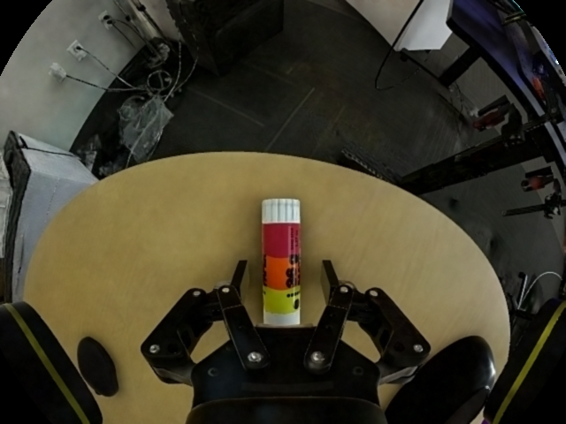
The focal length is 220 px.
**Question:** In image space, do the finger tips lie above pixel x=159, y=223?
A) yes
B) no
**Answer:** B

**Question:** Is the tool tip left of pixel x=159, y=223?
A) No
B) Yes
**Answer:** A

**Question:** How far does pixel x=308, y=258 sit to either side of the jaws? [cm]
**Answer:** 2.0 centimeters right.

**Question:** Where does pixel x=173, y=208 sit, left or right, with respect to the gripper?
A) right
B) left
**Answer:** B

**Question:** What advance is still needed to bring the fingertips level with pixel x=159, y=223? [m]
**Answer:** 0.015 meters.

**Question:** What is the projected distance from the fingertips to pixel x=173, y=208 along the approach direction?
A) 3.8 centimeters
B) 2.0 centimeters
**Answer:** B

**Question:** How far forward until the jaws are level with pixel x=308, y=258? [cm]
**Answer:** 0.6 centimeters.

